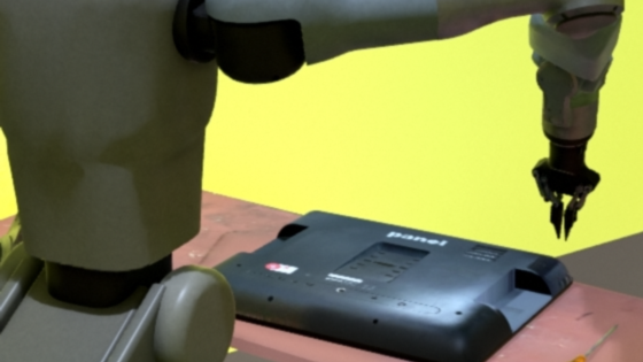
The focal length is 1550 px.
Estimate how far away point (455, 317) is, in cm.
202.7
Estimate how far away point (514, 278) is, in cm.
219.9
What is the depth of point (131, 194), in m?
1.706
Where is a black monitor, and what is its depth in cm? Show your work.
Position in the image: (335, 297)
Endpoints: (226, 258), (532, 320)
Size in the image = sqrt((532 - 226)^2 + (320 - 258)^2) = 312 px
Physical size: about 45.0 cm
Distance = focal length * physical size / size in the image = 1550 * 45.0 / 312 = 223.6 cm
